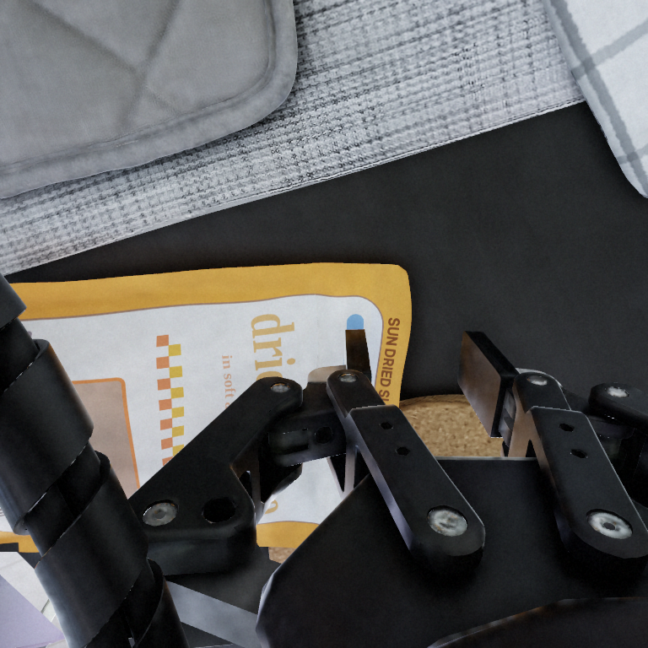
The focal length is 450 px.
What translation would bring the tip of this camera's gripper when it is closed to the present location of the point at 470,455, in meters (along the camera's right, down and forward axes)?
(0.038, 0.052, 0.047)

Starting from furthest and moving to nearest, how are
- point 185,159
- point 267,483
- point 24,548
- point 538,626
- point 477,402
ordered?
1. point 24,548
2. point 185,159
3. point 477,402
4. point 267,483
5. point 538,626

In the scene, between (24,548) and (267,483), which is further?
(24,548)

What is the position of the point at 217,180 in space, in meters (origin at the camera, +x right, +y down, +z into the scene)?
(-0.043, -0.058, 0.183)

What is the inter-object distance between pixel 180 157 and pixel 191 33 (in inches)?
1.69

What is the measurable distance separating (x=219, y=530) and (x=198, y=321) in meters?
0.124

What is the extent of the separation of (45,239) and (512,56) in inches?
7.78

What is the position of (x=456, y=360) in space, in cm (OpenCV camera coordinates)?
(6.2, 1.7, 21.2)

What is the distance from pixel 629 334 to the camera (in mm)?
207

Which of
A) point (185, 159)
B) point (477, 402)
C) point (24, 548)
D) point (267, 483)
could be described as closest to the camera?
point (267, 483)

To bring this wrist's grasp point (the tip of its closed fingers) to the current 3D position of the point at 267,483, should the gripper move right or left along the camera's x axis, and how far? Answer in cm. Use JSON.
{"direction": "left", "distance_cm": 4.7}

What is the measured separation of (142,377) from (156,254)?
5.3 centimetres

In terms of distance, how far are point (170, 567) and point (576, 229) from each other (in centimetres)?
19.2

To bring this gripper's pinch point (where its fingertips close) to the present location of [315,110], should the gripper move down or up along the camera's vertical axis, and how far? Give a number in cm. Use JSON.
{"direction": "up", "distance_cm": 9.3}

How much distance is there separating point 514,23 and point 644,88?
50 mm

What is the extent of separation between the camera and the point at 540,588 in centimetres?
6.8

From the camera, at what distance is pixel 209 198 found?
0.607 ft

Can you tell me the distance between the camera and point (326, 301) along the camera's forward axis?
0.646 ft

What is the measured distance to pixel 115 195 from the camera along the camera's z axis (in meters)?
0.184

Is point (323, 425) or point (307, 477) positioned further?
point (307, 477)

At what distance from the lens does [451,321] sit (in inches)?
8.08

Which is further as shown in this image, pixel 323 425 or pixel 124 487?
pixel 124 487

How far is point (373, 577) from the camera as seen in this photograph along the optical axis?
0.070 m

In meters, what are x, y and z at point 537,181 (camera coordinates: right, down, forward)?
(0.086, -0.057, 0.184)

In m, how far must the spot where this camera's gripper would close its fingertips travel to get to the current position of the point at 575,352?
0.092

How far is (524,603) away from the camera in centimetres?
6.6

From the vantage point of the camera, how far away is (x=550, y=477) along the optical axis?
8.4cm
